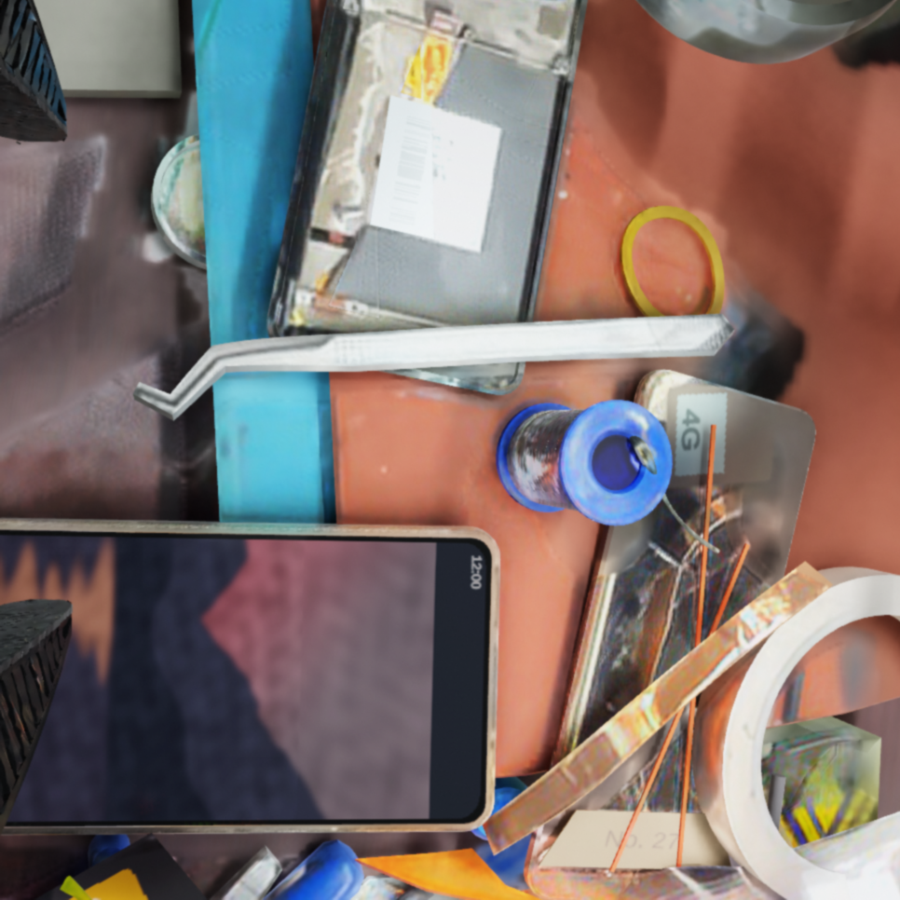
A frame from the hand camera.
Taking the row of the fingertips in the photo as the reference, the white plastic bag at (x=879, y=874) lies below it.
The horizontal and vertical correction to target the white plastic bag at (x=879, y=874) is 0.187 m to the right and 0.148 m down.
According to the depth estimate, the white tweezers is 0.254 m from the camera.
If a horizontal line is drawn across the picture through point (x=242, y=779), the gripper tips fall above it.
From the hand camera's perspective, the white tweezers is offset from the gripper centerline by 0.007 m up.
